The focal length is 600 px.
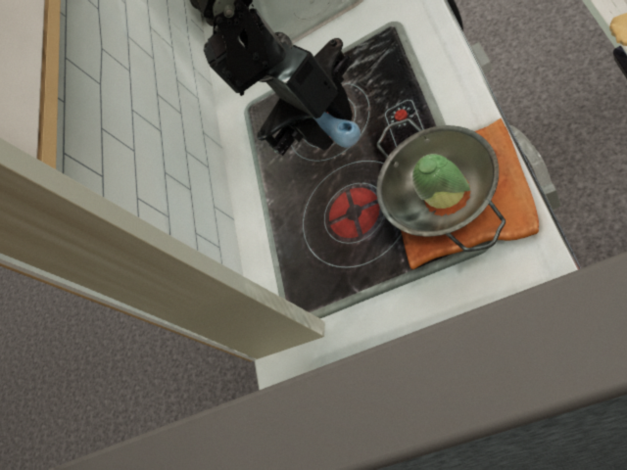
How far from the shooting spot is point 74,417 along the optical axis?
150.1 cm

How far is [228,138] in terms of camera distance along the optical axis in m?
0.675

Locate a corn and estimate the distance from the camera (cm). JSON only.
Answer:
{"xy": [431, 183], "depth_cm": 46.6}

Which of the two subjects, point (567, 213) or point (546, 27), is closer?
point (567, 213)

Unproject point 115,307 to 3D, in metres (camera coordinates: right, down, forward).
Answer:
(-0.136, 0.050, 0.407)

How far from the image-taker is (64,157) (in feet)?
1.370

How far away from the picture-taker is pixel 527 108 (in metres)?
1.235

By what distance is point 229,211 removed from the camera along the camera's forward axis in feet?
2.040

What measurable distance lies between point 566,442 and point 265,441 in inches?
5.51

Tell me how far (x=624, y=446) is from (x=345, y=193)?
311 millimetres

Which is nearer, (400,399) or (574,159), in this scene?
(400,399)

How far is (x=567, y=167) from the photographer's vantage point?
1147mm

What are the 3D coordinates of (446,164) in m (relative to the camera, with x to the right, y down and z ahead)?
(0.103, -0.055, 0.468)

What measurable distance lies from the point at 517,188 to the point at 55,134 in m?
0.344

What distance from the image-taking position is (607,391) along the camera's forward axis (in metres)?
0.195

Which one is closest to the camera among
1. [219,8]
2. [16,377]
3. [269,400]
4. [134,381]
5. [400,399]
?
[400,399]

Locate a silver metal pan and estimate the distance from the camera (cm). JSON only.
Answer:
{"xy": [412, 209], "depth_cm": 50.9}

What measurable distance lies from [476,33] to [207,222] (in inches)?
40.55

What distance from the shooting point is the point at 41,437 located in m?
1.530
